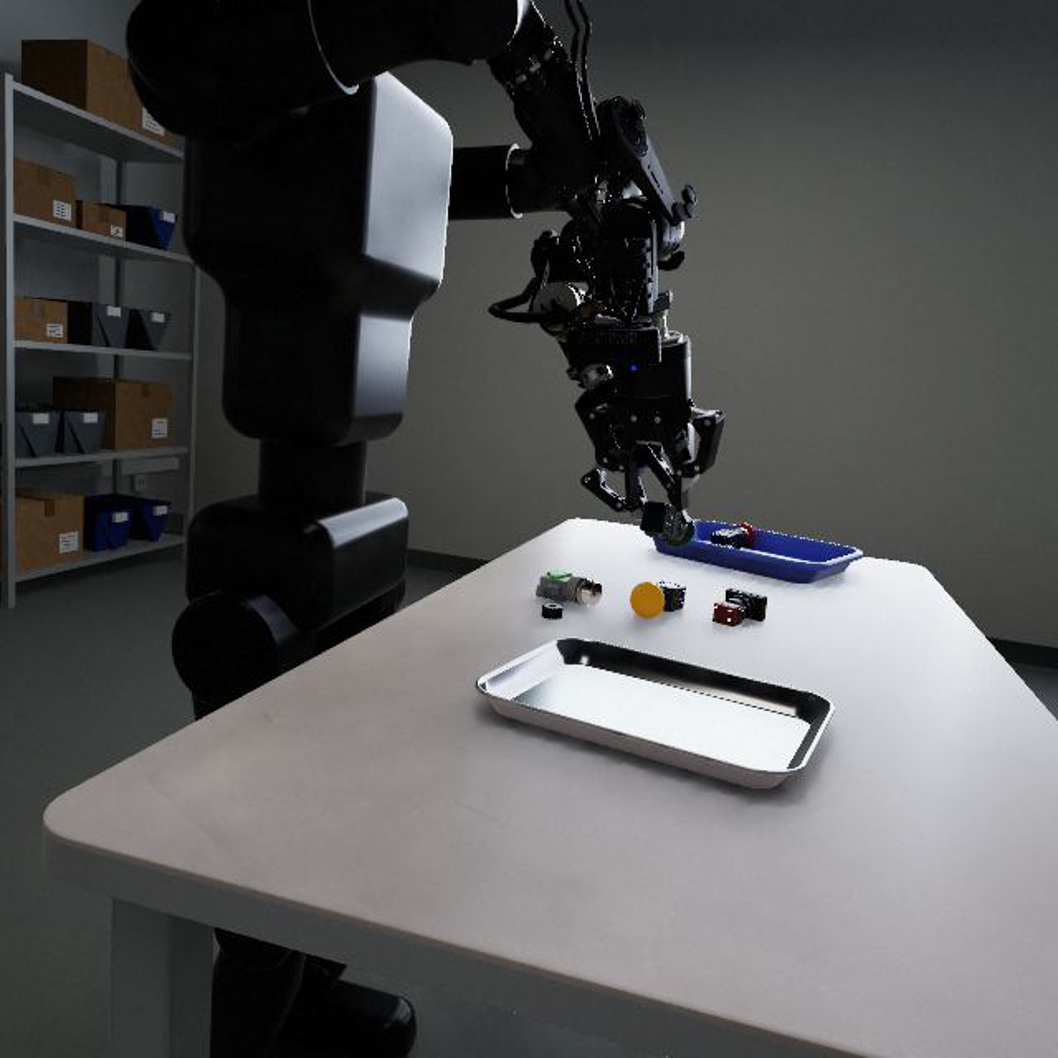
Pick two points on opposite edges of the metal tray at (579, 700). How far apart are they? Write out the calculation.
Physical size ≈ 23.7 cm
Opposite edges: (496, 668), (814, 748)
Apparent size = √((814 − 496)² + (748 − 668)²) = 328 px
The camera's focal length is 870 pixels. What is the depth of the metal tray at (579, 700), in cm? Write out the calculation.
Distance = focal length × physical size ÷ apparent size = 870 × 23.7 ÷ 328 = 62.9 cm
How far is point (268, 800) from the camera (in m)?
0.479
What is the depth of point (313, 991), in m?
1.253
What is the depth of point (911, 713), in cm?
71.9
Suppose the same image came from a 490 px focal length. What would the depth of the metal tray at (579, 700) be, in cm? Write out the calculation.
Distance = focal length × physical size ÷ apparent size = 490 × 23.7 ÷ 328 = 35.4 cm
